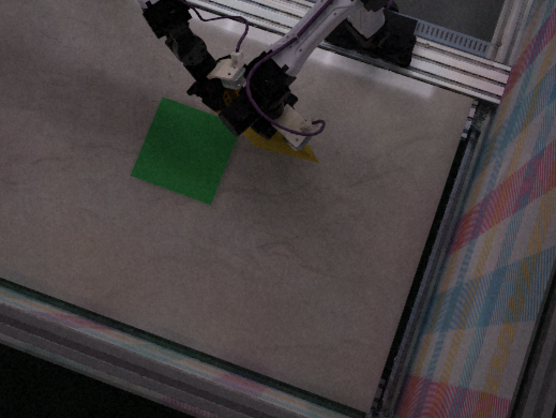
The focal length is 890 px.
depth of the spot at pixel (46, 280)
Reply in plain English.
The spot at pixel (46, 280) sits about 193 cm away.

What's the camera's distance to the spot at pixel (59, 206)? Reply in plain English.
Maybe 195 cm.

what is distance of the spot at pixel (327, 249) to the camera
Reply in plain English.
192 cm or so.

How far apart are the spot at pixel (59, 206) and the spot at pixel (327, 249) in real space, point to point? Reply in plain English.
It's about 59 cm.

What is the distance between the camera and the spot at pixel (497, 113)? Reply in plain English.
About 193 cm from the camera.

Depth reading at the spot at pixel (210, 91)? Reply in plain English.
Roughly 179 cm.

